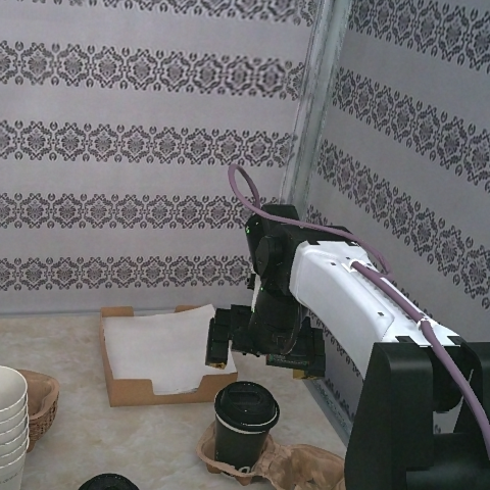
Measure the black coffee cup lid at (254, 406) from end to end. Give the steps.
True span ~ 9.2 cm
Endpoints: (214, 406), (278, 406)
Apparent span = 278 - 214 = 64 px
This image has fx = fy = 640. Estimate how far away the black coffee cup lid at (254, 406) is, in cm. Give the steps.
Distance = focal length * true span / apparent span = 640 * 9.2 / 64 = 92.0 cm
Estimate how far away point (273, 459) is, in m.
0.891
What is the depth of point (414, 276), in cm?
94.5
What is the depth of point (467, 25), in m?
0.832
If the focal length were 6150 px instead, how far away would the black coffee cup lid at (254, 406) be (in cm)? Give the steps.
Distance = focal length * true span / apparent span = 6150 * 9.2 / 64 = 884.1 cm
